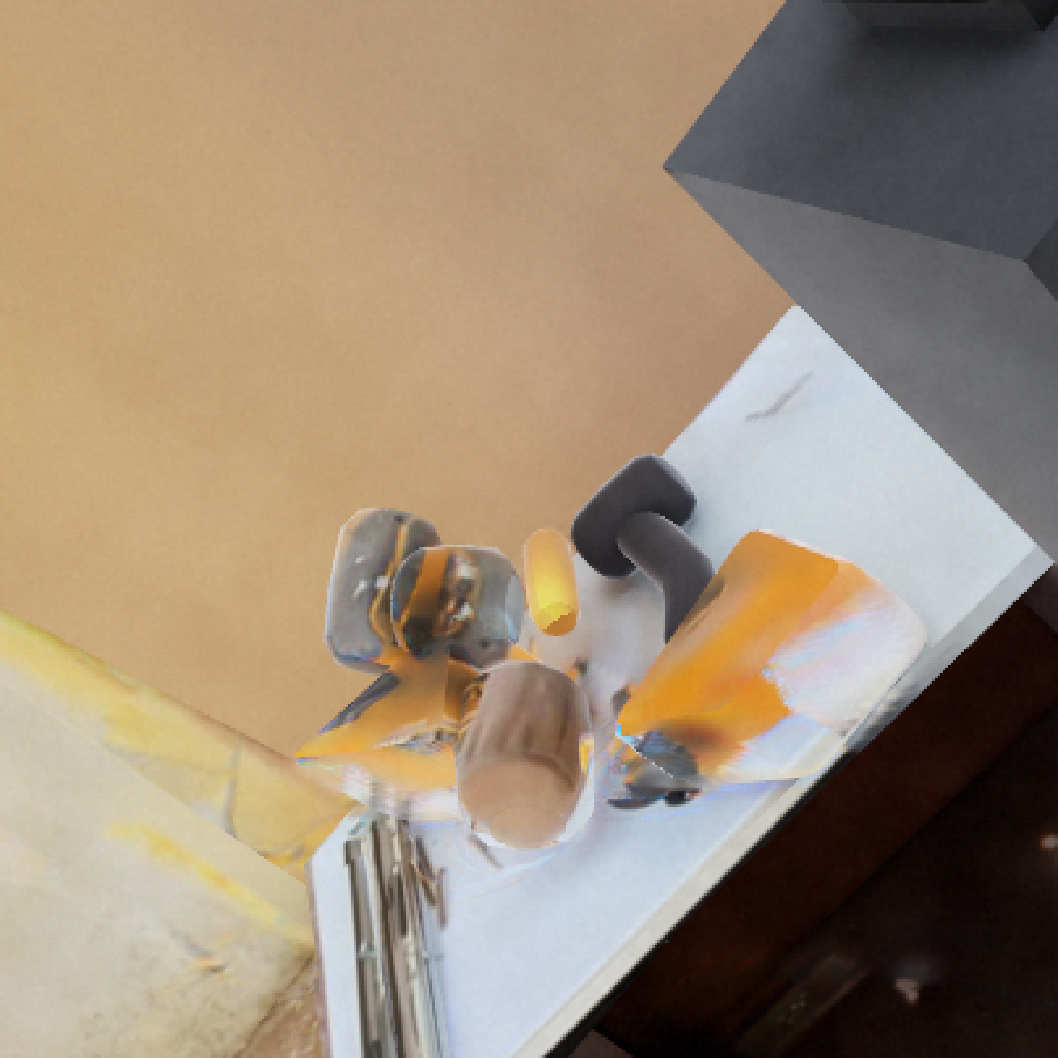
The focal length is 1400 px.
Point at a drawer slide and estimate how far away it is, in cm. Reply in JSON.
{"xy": [394, 852], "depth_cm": 96.6}
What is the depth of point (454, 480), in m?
1.351
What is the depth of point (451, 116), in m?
1.271
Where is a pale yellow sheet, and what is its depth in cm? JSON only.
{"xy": [242, 797], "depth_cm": 137.9}
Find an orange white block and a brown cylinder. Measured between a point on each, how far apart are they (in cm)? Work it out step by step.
Orange white block: pixel (745, 645), depth ≈ 68.8 cm
Brown cylinder: pixel (546, 742), depth ≈ 78.0 cm
Offset in the image plane ≈ 11.3 cm
Depth offset = 78.0 − 68.8 = 9.2 cm
Total distance = √(offset in the image plane² + depth offset²) = √(11.3² + 9.2²) = 14.6 cm
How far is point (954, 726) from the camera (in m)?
1.211
